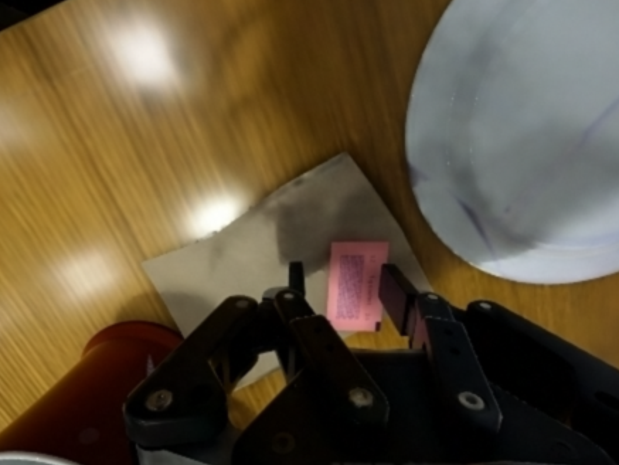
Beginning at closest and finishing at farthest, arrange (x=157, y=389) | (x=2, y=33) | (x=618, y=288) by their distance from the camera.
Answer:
(x=157, y=389) → (x=2, y=33) → (x=618, y=288)

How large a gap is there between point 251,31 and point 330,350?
15.1 centimetres

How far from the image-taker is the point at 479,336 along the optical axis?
118 mm

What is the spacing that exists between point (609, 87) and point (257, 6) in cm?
17.1

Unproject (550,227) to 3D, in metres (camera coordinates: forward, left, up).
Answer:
(0.169, -0.128, 0.002)

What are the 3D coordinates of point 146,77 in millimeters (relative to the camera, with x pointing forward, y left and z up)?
(150, 86, 81)

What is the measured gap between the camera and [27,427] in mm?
115

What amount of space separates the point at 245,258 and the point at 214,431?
11.5cm

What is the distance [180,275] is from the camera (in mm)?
181

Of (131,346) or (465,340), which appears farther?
(131,346)

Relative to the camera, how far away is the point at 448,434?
0.069 meters

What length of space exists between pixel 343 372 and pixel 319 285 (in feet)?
0.364

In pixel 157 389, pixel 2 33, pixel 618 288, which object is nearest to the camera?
pixel 157 389

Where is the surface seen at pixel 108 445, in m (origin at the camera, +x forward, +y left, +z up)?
(0.118, 0.086, -0.090)

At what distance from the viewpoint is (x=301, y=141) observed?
0.534 feet

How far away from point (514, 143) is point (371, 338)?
13.8 centimetres

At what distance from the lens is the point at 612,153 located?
159 mm

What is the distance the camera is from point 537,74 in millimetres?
147

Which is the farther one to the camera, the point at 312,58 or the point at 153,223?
the point at 153,223

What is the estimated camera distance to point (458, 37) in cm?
14.8

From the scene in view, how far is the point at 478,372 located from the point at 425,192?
11.0 centimetres

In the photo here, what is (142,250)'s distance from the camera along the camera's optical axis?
0.582 feet

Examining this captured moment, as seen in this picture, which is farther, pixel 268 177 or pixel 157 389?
pixel 268 177
